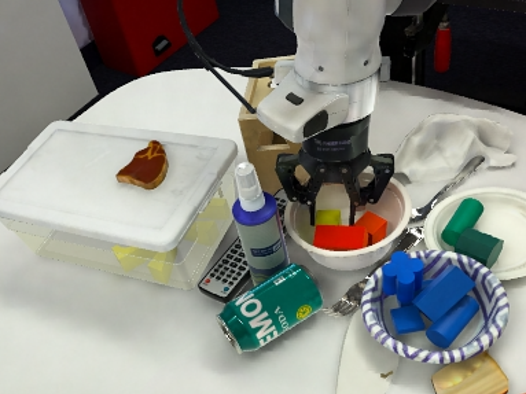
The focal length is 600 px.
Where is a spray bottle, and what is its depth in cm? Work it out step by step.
Position in the image: (263, 246)
Edge pixels: (241, 243), (282, 230)
Size in pixels = √((282 - 241)² + (243 - 230)²) = 43 px
Actual size ≈ 5.0 cm
Distance from the camera = focal length × actual size / size in pixels = 600 × 5.0 / 43 = 69.8 cm
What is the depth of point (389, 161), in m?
0.70
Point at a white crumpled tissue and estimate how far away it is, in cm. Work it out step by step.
Position in the image: (442, 155)
Edge pixels: (446, 112), (457, 174)
Size in pixels = √((457 - 446)² + (174 - 112)²) = 63 px
Actual size ≈ 8.5 cm
Distance from the camera = focal length × actual size / size in pixels = 600 × 8.5 / 63 = 81.0 cm
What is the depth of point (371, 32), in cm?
56.0
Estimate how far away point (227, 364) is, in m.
0.72
